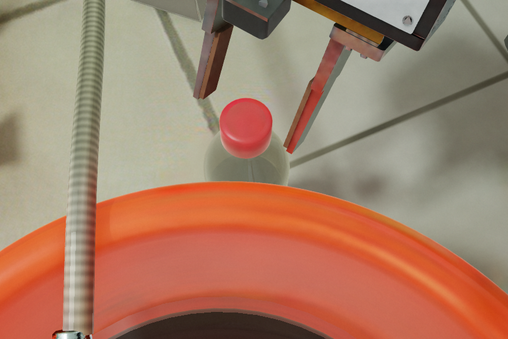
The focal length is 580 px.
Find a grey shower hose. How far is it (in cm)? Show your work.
Position in the image: (85, 128)
Opposite edges: (69, 166), (97, 167)
Span in the image = √((97 - 69)² + (167 - 166)²) = 28 px
Physical span ≈ 1.2 cm
Depth = focal length · physical span / span in the image = 580 · 1.2 / 28 = 24.9 cm
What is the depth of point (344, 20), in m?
0.263
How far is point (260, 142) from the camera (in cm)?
33.8
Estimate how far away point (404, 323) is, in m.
0.279
